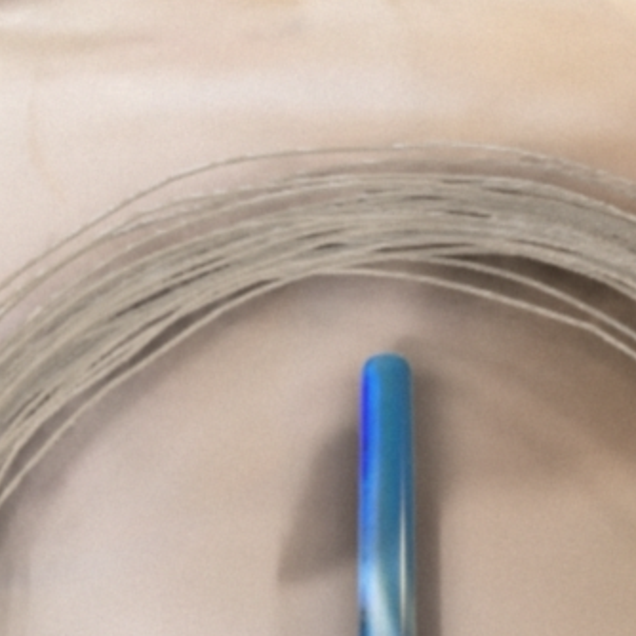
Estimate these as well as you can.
camera depth of pixel x=343, y=219: 12 centimetres
the blue pen near x=387, y=438 depth (from camera): 11 centimetres
pixel x=442, y=202 depth estimate: 13 centimetres
pixel x=372, y=225 depth estimate: 12 centimetres
